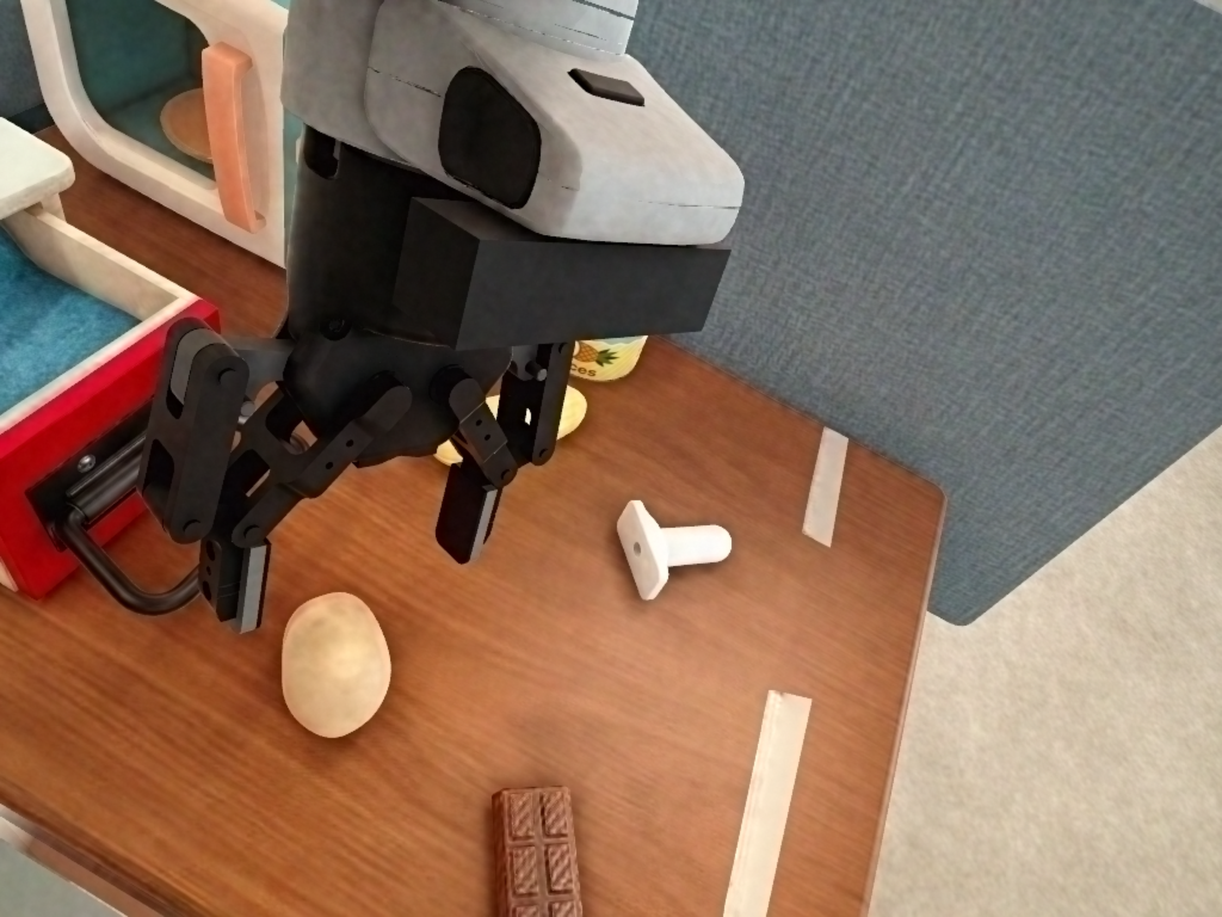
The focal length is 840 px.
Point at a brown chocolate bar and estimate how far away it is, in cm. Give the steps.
Position in the image: (522, 868)
Opposite edges: (494, 854), (576, 850)
Apparent size = √((576 - 494)² + (854 - 850)²) = 82 px
Actual size ≈ 3.2 cm
Depth = focal length · actual size / apparent size = 840 · 3.2 / 82 = 32.8 cm
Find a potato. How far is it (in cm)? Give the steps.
Position in the image: (316, 666)
Opposite edges: (336, 592), (336, 736)
Apparent size = 736 - 592 = 144 px
Actual size ≈ 5.6 cm
Depth = focal length · actual size / apparent size = 840 · 5.6 / 144 = 32.7 cm
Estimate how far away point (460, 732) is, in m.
0.354
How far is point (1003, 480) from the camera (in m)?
0.520
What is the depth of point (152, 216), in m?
0.491
